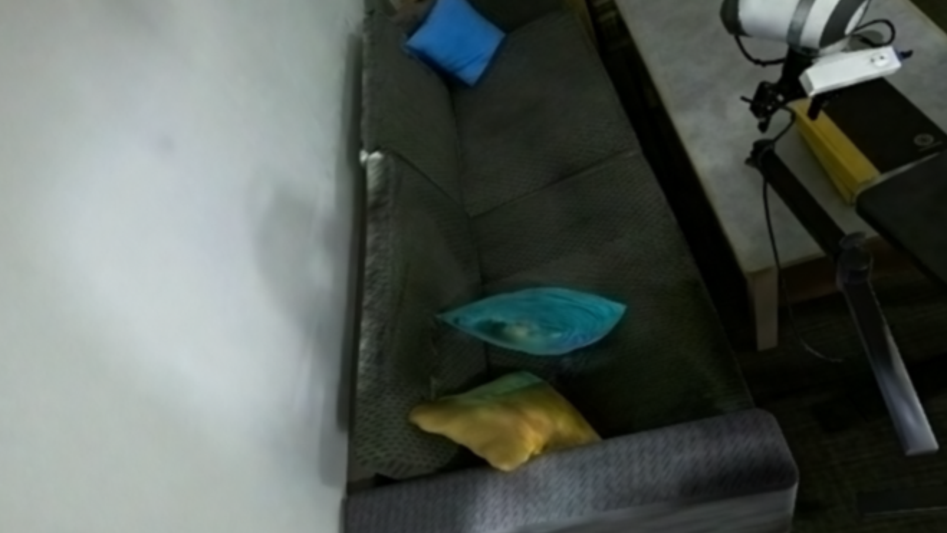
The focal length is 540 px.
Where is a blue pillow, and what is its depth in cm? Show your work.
Pixel: (466, 52)
Edge pixels: (428, 15), (489, 60)
Apparent span = sqrt((489 - 428)^2 + (60 - 15)^2) = 76 px
Actual span ≈ 25.4 cm
Distance from the camera = focal length * actual span / apparent span = 540 * 25.4 / 76 = 180.5 cm
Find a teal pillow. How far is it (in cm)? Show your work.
Pixel: (545, 312)
Edge pixels: (439, 313), (614, 325)
Apparent span = sqrt((614 - 439)^2 + (325 - 313)^2) = 175 px
Actual span ≈ 36.0 cm
Distance from the camera = focal length * actual span / apparent span = 540 * 36.0 / 175 = 111.1 cm
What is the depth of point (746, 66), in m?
1.37
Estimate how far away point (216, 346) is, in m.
0.92
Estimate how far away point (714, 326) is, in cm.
113.2
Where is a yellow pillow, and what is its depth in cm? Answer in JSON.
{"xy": [512, 437], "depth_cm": 91.4}
